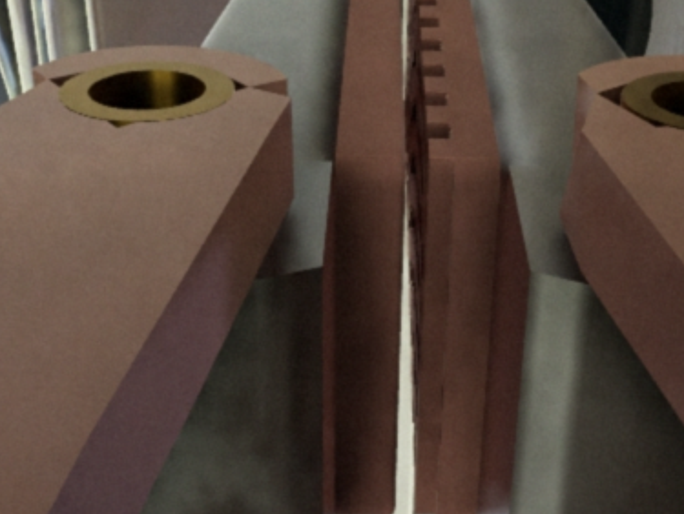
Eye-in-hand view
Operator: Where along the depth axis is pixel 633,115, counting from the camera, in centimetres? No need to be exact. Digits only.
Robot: 4
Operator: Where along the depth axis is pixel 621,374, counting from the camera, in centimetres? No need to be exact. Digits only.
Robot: 4
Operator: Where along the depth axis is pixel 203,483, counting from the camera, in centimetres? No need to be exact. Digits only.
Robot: 5
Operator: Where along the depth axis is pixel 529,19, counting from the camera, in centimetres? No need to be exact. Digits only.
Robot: 7
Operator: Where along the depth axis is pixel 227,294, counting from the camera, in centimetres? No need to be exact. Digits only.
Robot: 4
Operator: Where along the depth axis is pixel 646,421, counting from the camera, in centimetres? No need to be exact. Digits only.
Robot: 4
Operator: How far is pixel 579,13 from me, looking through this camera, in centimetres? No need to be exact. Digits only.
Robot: 7
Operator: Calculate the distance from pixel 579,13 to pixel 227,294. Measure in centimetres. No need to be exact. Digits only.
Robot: 4
